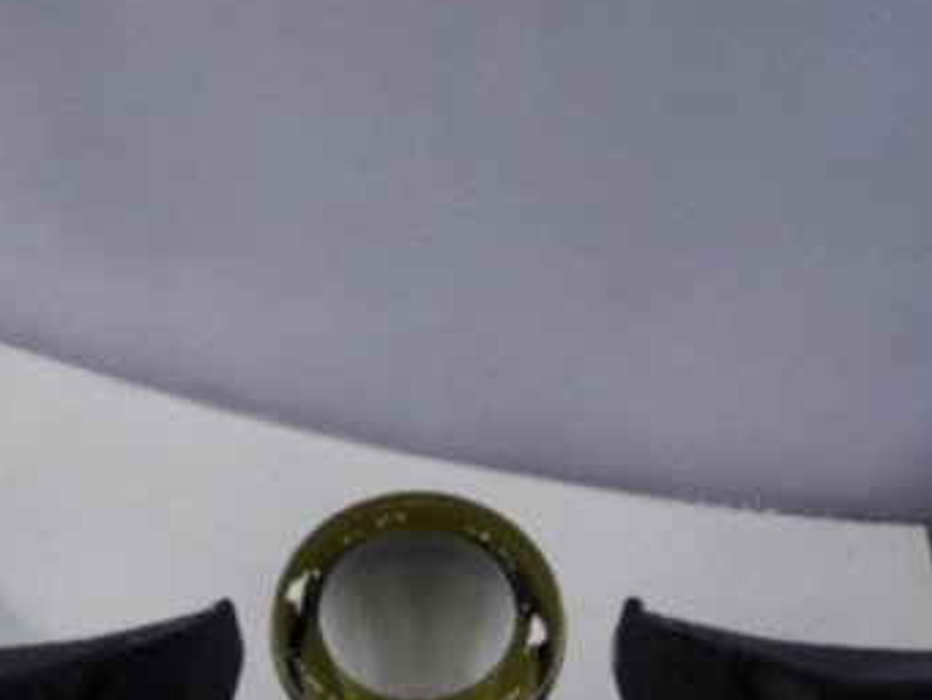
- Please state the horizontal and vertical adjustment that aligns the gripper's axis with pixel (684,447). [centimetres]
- It's 15.6 cm to the right and 14.8 cm down in the gripper's frame.
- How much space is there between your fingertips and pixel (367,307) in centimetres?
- That's about 27.5 cm.
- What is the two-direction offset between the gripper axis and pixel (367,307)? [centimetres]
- The sideways and vertical offset from the gripper's axis to pixel (367,307) is 3.5 cm to the left and 6.4 cm down.
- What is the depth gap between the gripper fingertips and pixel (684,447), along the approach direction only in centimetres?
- Around 24.2 cm forward.
